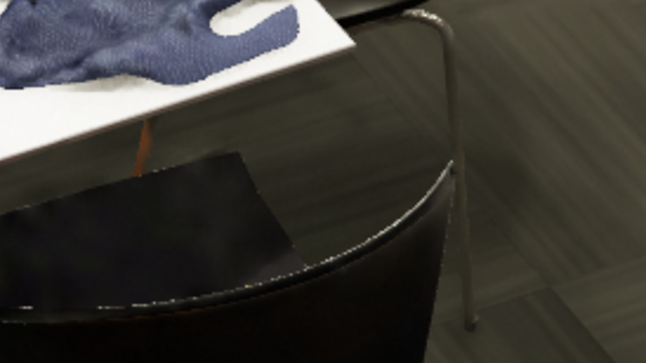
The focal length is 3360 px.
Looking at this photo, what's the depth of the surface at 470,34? The surface at 470,34 sits about 435 centimetres away.
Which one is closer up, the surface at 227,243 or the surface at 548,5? The surface at 227,243 is in front.
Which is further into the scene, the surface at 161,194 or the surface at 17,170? The surface at 17,170 is further.
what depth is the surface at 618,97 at About 429 centimetres.
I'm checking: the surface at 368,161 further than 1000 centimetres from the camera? No
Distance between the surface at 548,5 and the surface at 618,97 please I get 19 centimetres.
